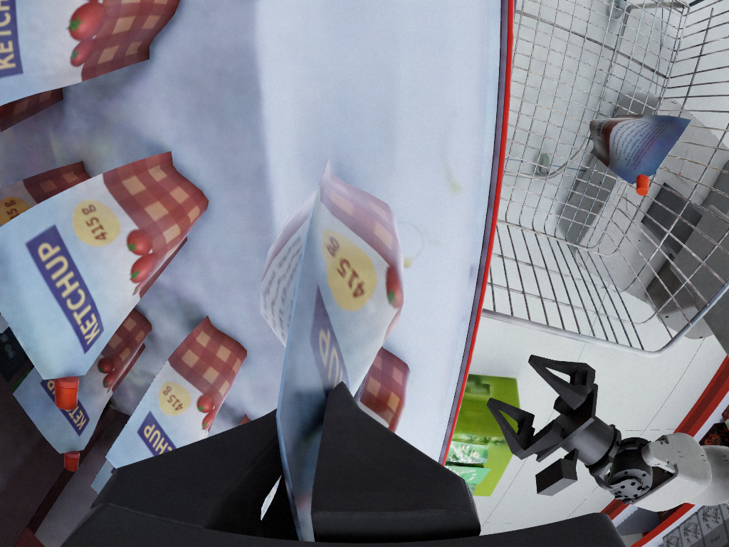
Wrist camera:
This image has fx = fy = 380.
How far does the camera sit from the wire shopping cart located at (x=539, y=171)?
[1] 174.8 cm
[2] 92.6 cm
2
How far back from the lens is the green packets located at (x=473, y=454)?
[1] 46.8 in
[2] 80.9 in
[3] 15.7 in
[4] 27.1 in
1
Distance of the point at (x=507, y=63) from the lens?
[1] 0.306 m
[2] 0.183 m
2
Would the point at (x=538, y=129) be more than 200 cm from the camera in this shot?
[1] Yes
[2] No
2
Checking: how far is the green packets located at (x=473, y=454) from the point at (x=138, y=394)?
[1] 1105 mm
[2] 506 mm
1
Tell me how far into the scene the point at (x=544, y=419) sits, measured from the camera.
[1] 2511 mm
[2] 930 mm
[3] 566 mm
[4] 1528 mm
4
